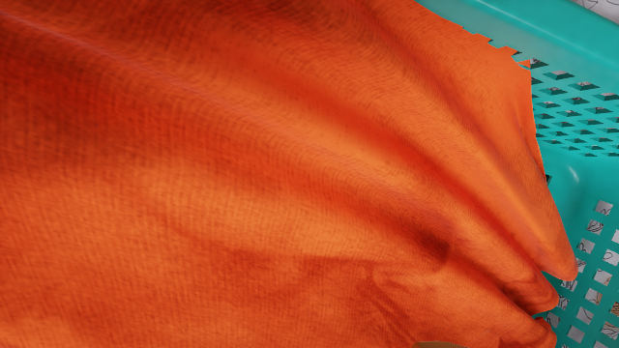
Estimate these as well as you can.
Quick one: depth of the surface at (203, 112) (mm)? 135 mm
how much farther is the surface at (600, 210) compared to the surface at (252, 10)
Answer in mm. 182 mm
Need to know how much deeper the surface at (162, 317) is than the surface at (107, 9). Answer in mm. 51 mm
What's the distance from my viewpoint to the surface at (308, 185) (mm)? 158 mm
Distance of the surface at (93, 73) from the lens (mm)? 117 mm
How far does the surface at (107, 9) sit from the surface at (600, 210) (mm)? 288 mm
